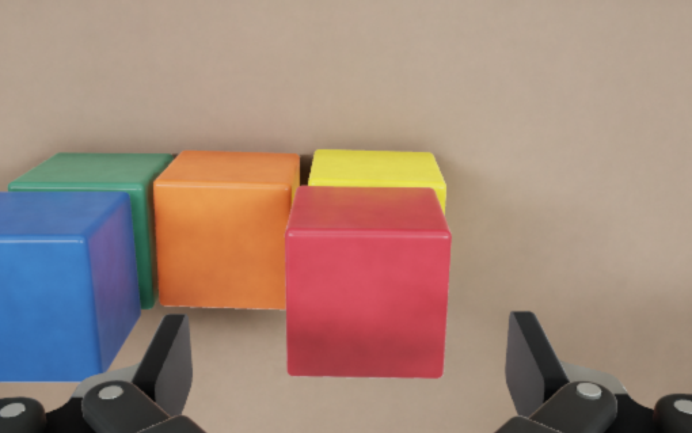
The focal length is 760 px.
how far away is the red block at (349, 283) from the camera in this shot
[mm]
Its depth is about 230 millimetres.
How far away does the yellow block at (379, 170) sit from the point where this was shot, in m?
Looks like 0.287 metres.
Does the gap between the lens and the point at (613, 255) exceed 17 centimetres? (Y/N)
Y
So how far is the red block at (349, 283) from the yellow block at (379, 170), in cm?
Looks like 6.9 centimetres.
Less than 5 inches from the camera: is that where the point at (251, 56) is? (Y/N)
N
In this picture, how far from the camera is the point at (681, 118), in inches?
The point at (681, 118) sits about 12.4 inches away.
